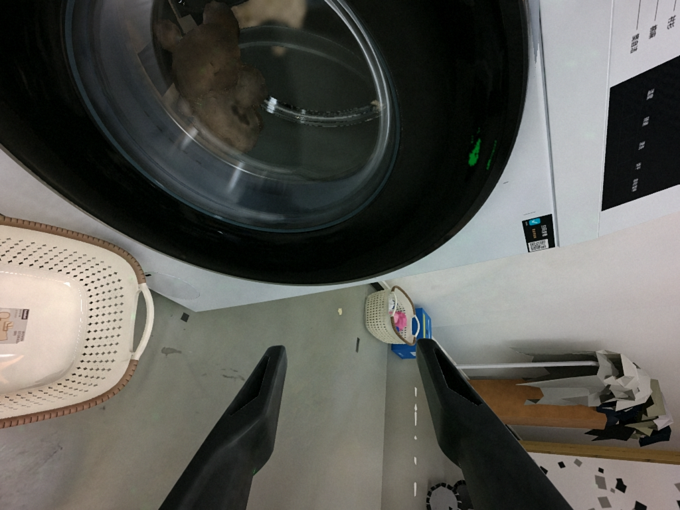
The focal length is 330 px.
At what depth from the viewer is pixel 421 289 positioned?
1.644 meters

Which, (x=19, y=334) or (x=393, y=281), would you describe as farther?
(x=393, y=281)

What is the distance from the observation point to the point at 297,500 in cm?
92.5

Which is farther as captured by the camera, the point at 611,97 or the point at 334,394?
the point at 334,394

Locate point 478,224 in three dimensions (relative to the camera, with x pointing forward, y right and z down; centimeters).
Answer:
(38.0, 16.1, -3.5)

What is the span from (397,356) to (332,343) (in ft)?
2.136

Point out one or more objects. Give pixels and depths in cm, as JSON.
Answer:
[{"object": "white laundry basket", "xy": [34, 362], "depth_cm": 50.3}, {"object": "washer filter cover", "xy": [160, 283], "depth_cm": 61.6}]

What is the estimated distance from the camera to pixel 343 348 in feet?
4.257

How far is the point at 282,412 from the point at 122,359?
1.821 ft

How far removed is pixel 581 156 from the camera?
29.4 centimetres

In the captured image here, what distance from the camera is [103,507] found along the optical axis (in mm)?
547

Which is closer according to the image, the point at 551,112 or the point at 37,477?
the point at 551,112

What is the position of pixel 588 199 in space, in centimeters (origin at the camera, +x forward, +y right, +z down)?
(33.5, 25.5, -5.7)

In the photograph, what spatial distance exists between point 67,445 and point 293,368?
1.904ft

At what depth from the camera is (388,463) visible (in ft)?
4.684

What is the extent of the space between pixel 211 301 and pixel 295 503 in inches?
26.26

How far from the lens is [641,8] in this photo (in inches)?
8.17

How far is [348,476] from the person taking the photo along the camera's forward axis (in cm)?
116.0
